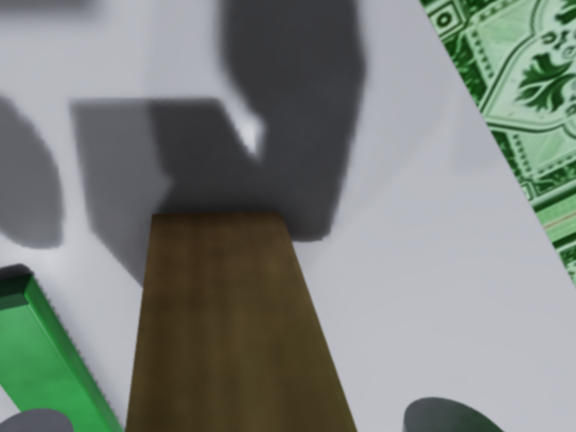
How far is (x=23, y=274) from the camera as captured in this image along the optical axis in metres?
0.152

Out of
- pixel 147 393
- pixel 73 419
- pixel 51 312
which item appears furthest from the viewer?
pixel 73 419

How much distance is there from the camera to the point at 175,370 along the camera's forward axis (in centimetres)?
10.0

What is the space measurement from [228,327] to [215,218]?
0.160ft

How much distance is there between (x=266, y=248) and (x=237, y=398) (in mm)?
52

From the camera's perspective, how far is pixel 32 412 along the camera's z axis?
0.324 ft

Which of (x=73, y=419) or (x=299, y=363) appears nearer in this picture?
(x=299, y=363)

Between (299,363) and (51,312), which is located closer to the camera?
(299,363)

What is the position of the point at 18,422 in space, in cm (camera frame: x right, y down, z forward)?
(-6.4, 4.9, 9.6)

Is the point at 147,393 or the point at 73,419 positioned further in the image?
the point at 73,419

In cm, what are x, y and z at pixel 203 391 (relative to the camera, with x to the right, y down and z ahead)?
(-2.0, 3.8, 9.7)

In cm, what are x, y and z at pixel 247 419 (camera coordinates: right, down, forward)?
(-1.0, 4.1, 9.4)

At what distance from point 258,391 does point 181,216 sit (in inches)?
2.77

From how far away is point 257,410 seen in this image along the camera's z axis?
96mm

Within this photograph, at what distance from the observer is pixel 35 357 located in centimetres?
16.3

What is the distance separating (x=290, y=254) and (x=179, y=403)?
2.31 inches

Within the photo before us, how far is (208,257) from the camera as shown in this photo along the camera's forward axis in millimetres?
134

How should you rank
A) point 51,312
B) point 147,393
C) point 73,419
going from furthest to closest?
point 73,419, point 51,312, point 147,393

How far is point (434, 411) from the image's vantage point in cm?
11.8

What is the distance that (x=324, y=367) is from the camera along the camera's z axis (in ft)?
0.353

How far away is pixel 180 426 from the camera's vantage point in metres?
0.090

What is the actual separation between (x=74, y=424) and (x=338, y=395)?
150 mm
